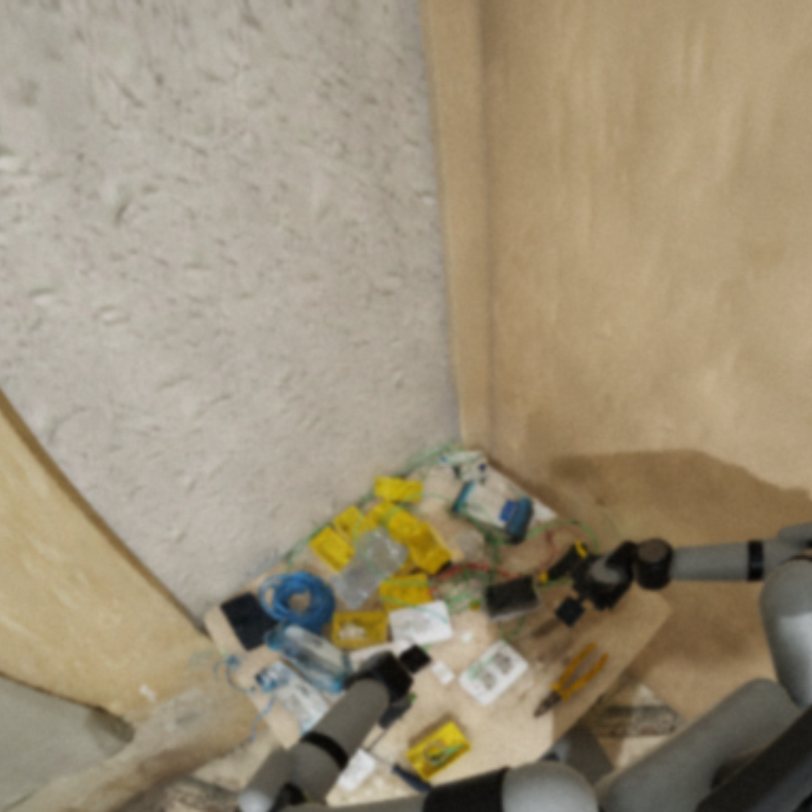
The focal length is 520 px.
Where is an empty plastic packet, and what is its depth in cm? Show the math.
Location: (380, 552)
Opposite edges: (339, 593), (392, 540)
Apparent size = √((392 - 339)² + (593 - 540)²) = 75 px
True size ≈ 16.2 cm
Depth = focal length · true size / apparent size = 520 · 16.2 / 75 = 112.3 cm
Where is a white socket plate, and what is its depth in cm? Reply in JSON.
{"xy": [422, 630], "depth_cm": 99.6}
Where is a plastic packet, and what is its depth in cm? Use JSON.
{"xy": [319, 660], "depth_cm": 93.7}
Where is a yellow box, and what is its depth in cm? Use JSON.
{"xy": [391, 490], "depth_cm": 121.5}
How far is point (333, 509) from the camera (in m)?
1.203
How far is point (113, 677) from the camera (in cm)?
93.0
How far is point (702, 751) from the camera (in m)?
0.312
